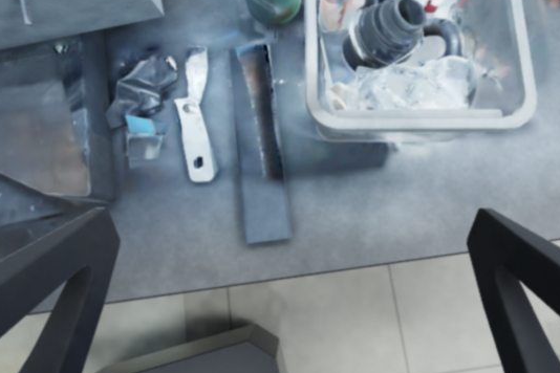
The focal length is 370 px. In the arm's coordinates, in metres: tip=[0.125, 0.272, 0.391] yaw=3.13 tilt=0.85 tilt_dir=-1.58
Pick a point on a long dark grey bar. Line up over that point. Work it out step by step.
Long dark grey bar: pixel (262, 215)
Where the gripper would land: (295, 236)
Error right in the image: about -0.034 m
Error up in the image: about 0.023 m
Image right, in the arm's axes = (cos(yaw), sin(yaw)) = (cos(3.13), sin(3.13)) = (-1.000, 0.012)
Image up, in the arm's axes = (-sin(yaw), cos(yaw)) = (-0.012, -1.000)
Move = error right * image right + error up * image up = -0.034 * (-1.000, 0.012) + 0.023 * (-0.012, -1.000) = (0.034, -0.023) m
Goal = tip + move = (0.125, 0.272) + (0.034, -0.023) = (0.159, 0.249) m
Length of the move = sqrt(0.034^2 + (-0.023)^2) = 0.041 m
Lined up to begin with (within 0.02 m)? 0.041 >= 0.02, so no
